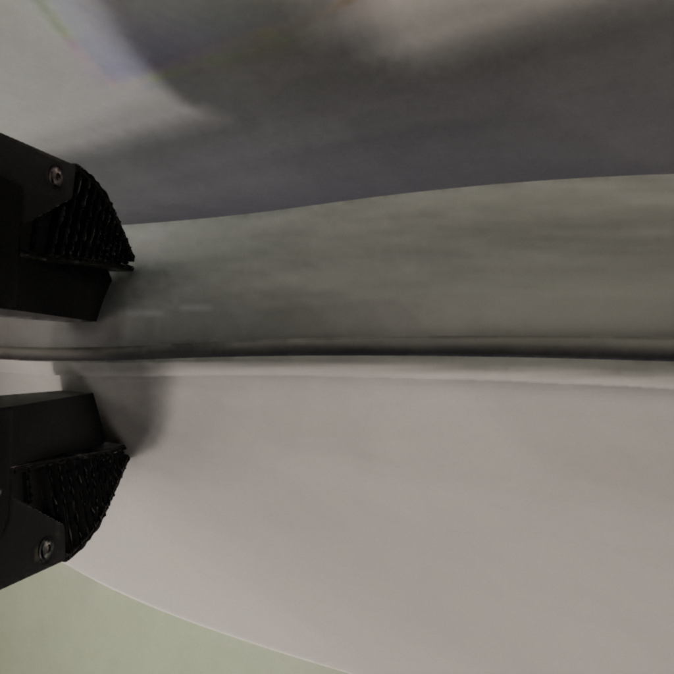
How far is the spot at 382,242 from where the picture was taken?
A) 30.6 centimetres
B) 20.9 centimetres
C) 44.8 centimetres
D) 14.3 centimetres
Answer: D
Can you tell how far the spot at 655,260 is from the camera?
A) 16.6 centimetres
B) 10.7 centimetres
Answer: B
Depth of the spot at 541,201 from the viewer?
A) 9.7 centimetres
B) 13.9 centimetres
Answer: B
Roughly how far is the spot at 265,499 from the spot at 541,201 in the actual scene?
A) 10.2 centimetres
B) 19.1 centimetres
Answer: A
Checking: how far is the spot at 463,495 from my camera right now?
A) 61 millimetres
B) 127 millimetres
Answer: B
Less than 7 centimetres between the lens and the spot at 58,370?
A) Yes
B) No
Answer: B
